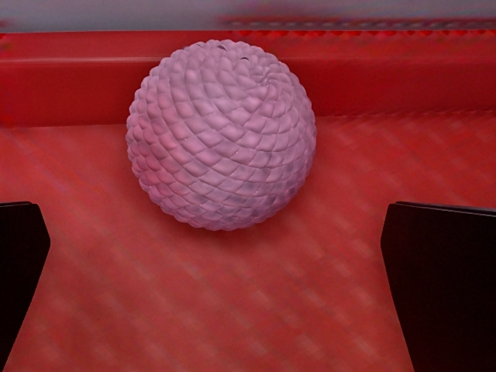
Laterally, point 122,257 lies away from the gripper tips by 2.3cm left.
In the pointing direction, the distance still to close between the jaws and point 122,257 is 0.8cm.
Point 157,140 is located 2.0cm from the end effector's fingertips.
For the fingers to line up with point 177,270, the hand should shift 1.0cm left.
